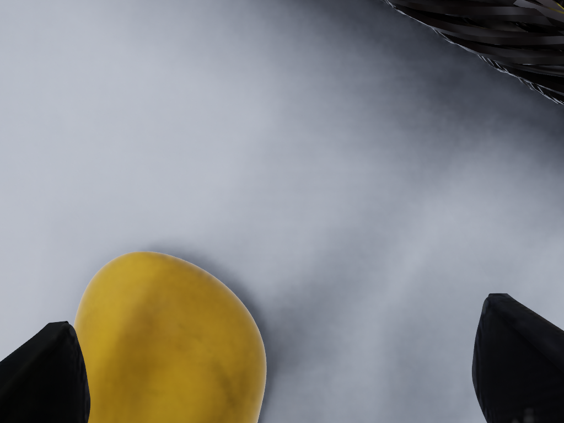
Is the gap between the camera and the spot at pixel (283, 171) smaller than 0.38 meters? yes
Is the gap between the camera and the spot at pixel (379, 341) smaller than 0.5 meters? yes
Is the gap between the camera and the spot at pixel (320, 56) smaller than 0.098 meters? no
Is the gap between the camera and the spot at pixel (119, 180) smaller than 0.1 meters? no
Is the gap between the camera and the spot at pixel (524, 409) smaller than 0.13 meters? yes
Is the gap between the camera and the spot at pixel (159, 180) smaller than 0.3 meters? yes
